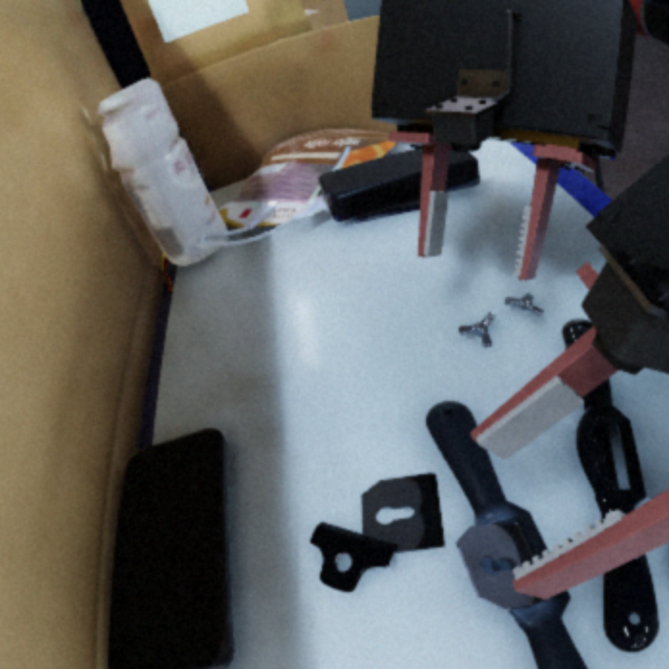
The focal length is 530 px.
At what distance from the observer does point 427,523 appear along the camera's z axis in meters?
0.245

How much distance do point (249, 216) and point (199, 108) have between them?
0.179 meters

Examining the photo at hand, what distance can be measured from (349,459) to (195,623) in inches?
4.87

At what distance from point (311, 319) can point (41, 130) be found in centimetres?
26.6

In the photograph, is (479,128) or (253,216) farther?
(253,216)

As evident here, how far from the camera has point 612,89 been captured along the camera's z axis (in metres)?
0.219

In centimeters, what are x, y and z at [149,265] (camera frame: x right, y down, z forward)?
(-18.5, -7.7, 51.4)

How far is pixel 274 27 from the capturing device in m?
0.552

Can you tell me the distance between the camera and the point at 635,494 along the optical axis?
218mm

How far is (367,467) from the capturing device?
28.3 cm

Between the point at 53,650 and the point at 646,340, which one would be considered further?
the point at 53,650

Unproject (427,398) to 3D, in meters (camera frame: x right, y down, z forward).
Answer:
(0.055, 0.037, 0.309)

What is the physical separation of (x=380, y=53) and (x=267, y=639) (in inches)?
13.06

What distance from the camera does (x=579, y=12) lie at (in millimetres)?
219

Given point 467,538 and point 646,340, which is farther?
point 467,538

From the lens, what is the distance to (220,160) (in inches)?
25.46

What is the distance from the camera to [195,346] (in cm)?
41.5
